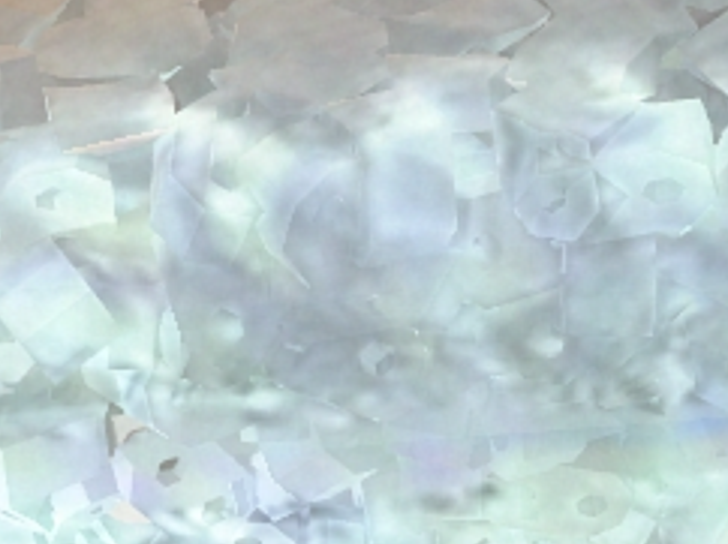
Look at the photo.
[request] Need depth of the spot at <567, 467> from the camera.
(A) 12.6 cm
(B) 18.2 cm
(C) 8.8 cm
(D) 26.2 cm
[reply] B
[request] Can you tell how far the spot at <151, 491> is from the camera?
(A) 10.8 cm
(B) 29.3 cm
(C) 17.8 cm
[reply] C
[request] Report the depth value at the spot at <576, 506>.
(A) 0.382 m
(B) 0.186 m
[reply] B
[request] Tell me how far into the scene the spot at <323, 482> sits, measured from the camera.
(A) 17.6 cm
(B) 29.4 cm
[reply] A
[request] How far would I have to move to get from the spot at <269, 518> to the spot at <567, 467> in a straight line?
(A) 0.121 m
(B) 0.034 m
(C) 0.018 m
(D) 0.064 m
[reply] B
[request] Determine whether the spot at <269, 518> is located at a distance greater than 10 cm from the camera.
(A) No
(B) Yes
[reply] B
